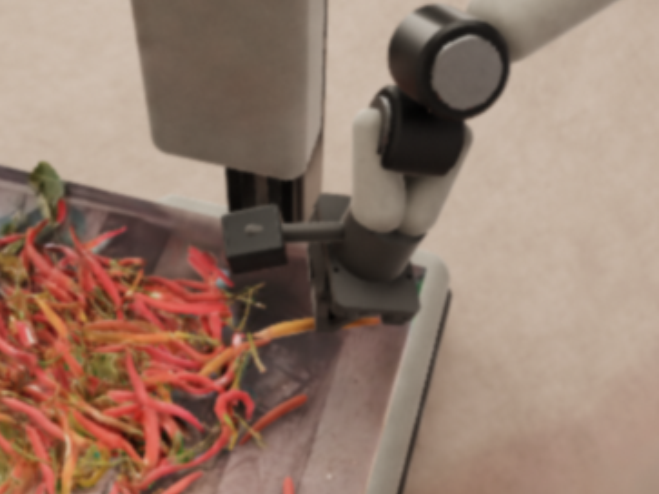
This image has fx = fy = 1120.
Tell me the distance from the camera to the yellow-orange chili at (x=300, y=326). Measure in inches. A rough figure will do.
35 in

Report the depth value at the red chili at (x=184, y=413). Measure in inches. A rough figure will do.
35 in

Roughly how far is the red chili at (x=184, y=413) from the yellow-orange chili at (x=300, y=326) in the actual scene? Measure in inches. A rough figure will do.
5 in

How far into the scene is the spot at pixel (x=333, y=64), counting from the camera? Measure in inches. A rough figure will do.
85 in

